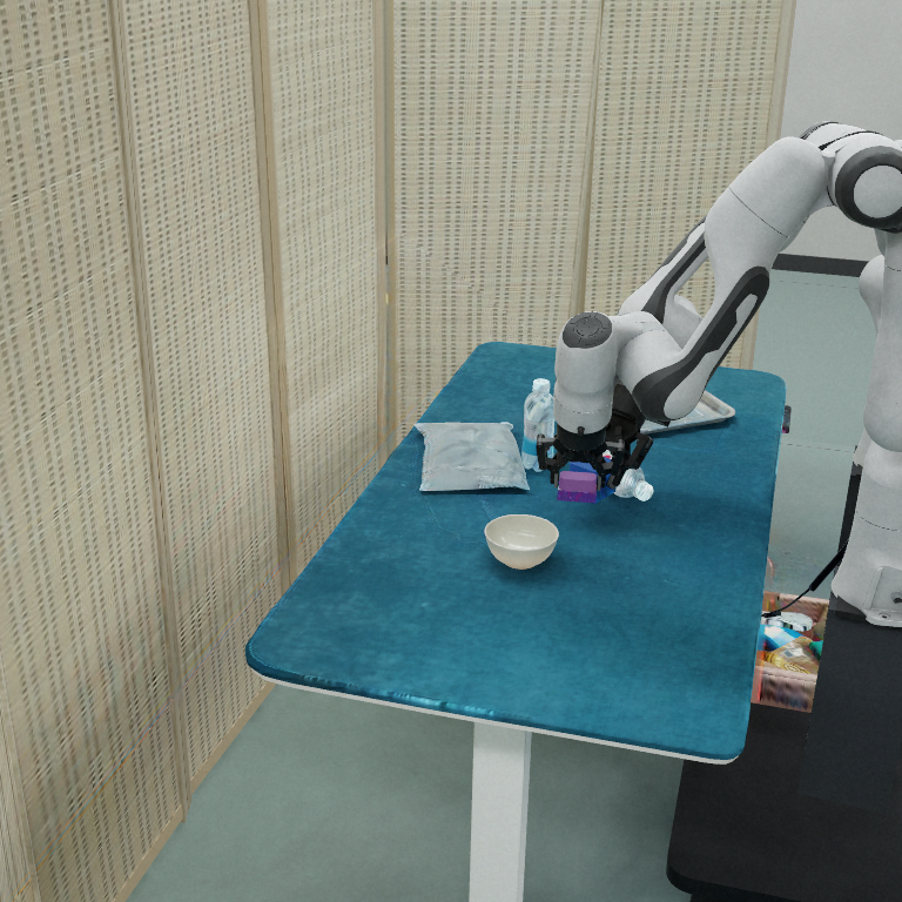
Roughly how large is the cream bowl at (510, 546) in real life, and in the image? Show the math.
Actual size ≈ 10.8 cm
Opposite edges: (487, 542), (556, 542)
Size in the image = 556 − 487 = 69 px
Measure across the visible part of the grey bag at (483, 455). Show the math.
Actual size ≈ 18.1 cm
Opposite edges: (422, 457), (520, 455)
Size in the image = √((520 − 422)² + (457 − 455)²) = 98 px
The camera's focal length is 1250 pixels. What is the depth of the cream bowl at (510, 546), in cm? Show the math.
Depth = focal length × actual size / size in the image = 1250 × 10.8 / 69 = 195.7 cm
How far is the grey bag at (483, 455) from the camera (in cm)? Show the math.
Depth = focal length × actual size / size in the image = 1250 × 18.1 / 98 = 230.9 cm
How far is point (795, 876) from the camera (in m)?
2.229
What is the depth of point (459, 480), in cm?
224.1
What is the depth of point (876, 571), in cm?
185.4
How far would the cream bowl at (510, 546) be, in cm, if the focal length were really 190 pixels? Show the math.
Depth = focal length × actual size / size in the image = 190 × 10.8 / 69 = 29.7 cm
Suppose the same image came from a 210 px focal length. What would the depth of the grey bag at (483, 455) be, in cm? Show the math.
Depth = focal length × actual size / size in the image = 210 × 18.1 / 98 = 38.8 cm
